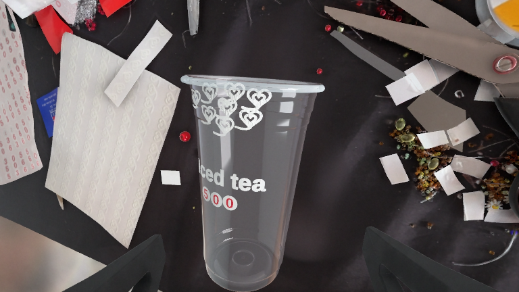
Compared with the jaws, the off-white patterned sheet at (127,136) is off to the left.
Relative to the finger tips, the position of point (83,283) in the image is lower.
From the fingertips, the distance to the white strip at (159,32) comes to 0.209 m.
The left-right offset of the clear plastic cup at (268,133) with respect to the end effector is 0.004 m to the right.
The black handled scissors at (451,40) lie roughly 0.160 m from the fingertips.
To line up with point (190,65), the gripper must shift left.
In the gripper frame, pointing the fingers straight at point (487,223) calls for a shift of 0.151 m to the right and 0.029 m down.
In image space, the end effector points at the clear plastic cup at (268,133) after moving up.
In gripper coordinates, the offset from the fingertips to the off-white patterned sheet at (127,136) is 0.140 m to the left, 0.011 m down and 0.162 m forward.
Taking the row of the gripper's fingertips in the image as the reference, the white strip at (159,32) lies above it.
